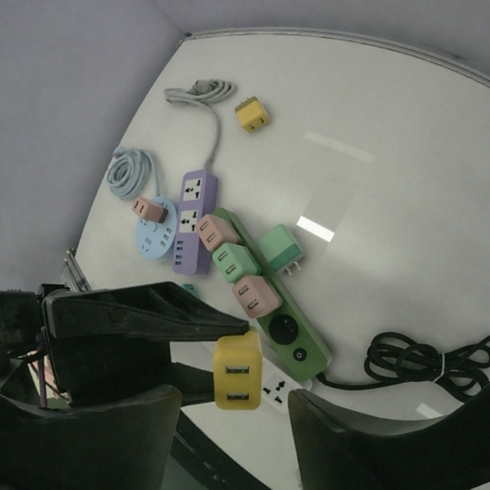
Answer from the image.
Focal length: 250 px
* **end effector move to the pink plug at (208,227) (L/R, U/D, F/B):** left: 3.6 cm, up: 1.8 cm, forward: 19.8 cm
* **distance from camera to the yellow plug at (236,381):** 12.2 cm
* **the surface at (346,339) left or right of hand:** right
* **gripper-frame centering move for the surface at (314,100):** right: 10.9 cm, up: 18.4 cm
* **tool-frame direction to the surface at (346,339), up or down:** down
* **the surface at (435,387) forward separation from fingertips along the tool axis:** 4.8 cm
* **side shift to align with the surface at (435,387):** right: 22.9 cm
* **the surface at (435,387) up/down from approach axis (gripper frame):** down: 12.5 cm
